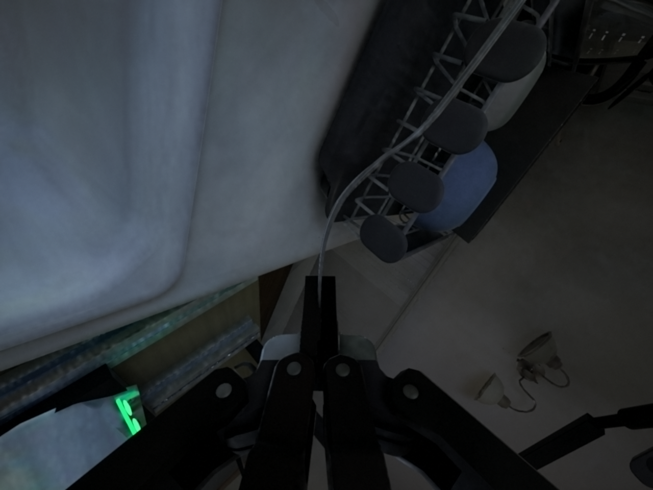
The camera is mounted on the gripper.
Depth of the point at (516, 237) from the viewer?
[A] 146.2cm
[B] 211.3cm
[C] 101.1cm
A
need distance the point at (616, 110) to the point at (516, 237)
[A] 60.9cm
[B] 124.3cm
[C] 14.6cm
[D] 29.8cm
A
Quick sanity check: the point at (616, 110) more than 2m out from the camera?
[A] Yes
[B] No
B
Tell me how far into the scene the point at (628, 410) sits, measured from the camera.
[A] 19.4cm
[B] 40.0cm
B
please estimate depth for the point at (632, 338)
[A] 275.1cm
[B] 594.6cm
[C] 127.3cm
C
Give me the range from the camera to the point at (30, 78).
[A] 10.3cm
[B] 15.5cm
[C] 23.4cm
C
